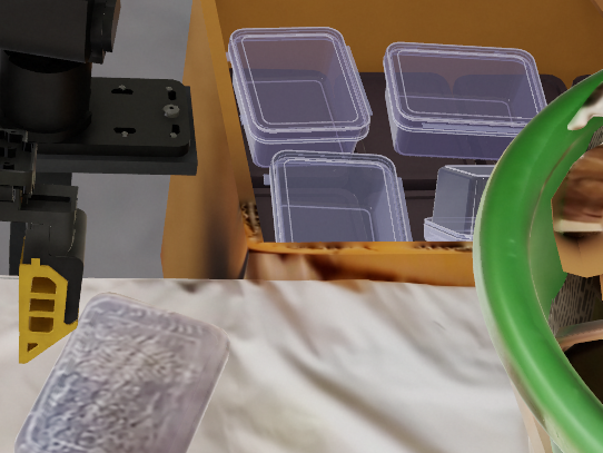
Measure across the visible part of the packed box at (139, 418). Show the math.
True size: about 9.1 cm
Edge pixels: (46, 378), (192, 441)
Size in pixels = sqrt((192 - 46)^2 + (441 - 378)^2) = 159 px
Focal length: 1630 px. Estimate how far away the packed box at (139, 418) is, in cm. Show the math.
Depth = focal length * true size / size in pixels = 1630 * 9.1 / 159 = 93.3 cm
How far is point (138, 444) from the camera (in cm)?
90.9
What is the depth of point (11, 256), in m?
1.20
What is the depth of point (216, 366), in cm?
95.1
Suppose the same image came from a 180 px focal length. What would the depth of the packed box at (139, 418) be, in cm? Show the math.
Depth = focal length * true size / size in pixels = 180 * 9.1 / 159 = 10.3 cm
